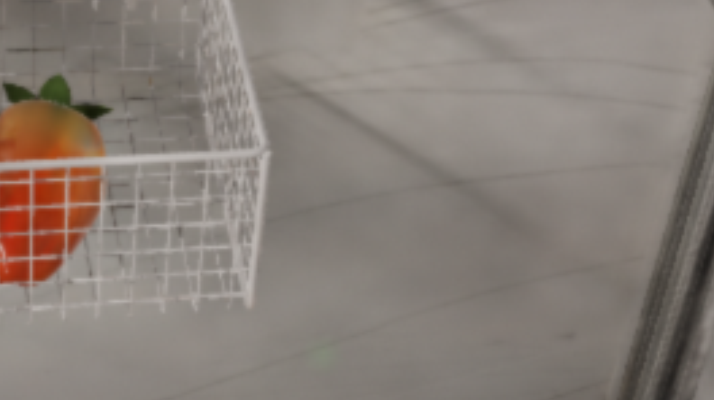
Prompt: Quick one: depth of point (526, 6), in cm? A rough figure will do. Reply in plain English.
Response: Roughly 98 cm from the viewpoint.

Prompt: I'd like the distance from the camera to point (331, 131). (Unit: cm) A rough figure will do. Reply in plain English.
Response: Close to 102 cm.

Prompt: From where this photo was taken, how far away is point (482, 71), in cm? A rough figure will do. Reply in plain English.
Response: I'd estimate 101 cm.

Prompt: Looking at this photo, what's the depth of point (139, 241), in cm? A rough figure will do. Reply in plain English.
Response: Its depth is about 104 cm.

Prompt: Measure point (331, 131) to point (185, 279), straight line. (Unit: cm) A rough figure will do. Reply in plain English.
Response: Just about 12 cm.

